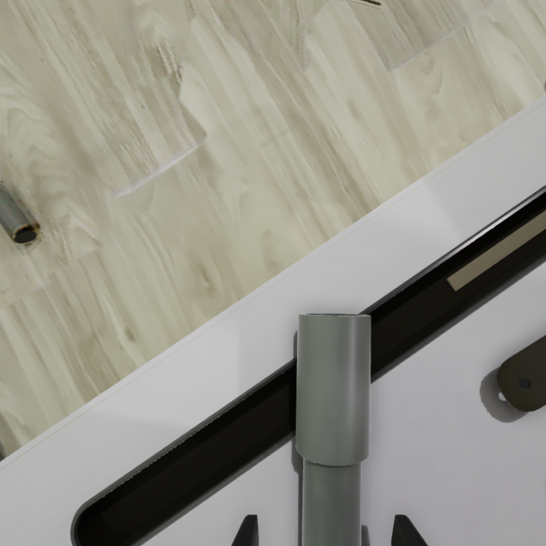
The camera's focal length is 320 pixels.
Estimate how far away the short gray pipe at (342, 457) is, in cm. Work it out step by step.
Physical size ~ 2.1 cm
Edges: (303, 457), (366, 458)
Size in pixels = sqrt((366 - 303)**2 + (458 - 457)**2) = 63 px
Depth = focal length * physical size / size in pixels = 320 * 2.1 / 63 = 10.7 cm
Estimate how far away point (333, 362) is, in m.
0.105
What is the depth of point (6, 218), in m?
0.379
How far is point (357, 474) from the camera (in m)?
0.109
